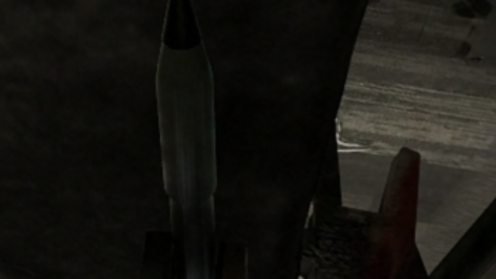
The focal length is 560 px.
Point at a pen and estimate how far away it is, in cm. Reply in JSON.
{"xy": [197, 183], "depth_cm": 11.0}
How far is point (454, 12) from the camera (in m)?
1.142
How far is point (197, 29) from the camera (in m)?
0.089
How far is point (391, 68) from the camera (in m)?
1.261
